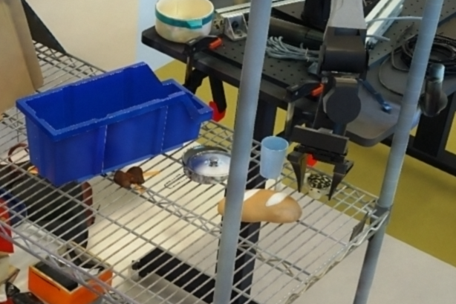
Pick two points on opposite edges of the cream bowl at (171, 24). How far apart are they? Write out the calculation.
Real span: about 12.4 cm
Edge pixels: (155, 17), (213, 17)
Span in pixels = 213 - 155 = 58 px
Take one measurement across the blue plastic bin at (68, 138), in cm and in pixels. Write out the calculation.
Real span: about 17.7 cm
Edge pixels: (103, 73), (130, 164)
Span in pixels = sqrt((130 - 103)^2 + (164 - 73)^2) = 95 px
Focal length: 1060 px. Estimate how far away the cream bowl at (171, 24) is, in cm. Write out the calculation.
Depth = focal length * real span / span in pixels = 1060 * 12.4 / 58 = 226.6 cm
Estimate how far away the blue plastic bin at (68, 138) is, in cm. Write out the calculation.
Depth = focal length * real span / span in pixels = 1060 * 17.7 / 95 = 197.5 cm
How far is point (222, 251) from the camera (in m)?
1.51
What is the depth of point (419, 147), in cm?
318.1
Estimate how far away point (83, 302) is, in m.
2.33
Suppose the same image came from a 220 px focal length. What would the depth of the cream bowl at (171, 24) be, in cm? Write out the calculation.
Depth = focal length * real span / span in pixels = 220 * 12.4 / 58 = 47.0 cm
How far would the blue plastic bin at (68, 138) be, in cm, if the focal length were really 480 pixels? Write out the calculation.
Depth = focal length * real span / span in pixels = 480 * 17.7 / 95 = 89.4 cm
